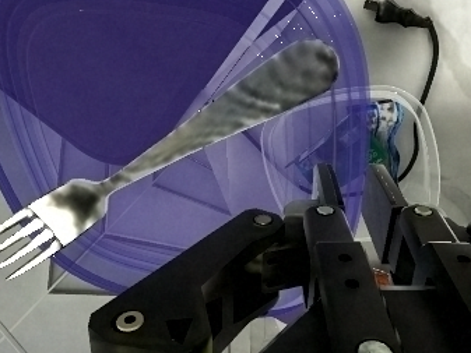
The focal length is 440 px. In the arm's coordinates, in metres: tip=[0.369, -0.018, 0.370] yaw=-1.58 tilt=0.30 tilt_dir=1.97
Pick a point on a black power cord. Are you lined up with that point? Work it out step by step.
Black power cord: at (404, 18)
Where the gripper would land: (388, 26)
Gap right in the picture ~ 0.013 m
Gap up in the picture ~ 0.012 m
Picture right, in the arm's axes = (cos(yaw), sin(yaw)) = (cos(-1.58), sin(-1.58)) = (-0.009, -1.000)
Picture up, in the arm's axes = (-sin(yaw), cos(yaw)) = (1.000, -0.009)
Move = gap right * picture right + gap up * picture up = 0.013 * (-0.009, -1.000) + 0.012 * (1.000, -0.009) = (0.012, -0.013) m
New position = tip + move = (0.369, -0.018) + (0.012, -0.013) = (0.381, -0.031) m
Length of the move = sqrt(0.012**2 + (-0.013)**2) = 0.018 m
Lined up (within 0.02 m)? 0.018 < 0.02, so yes
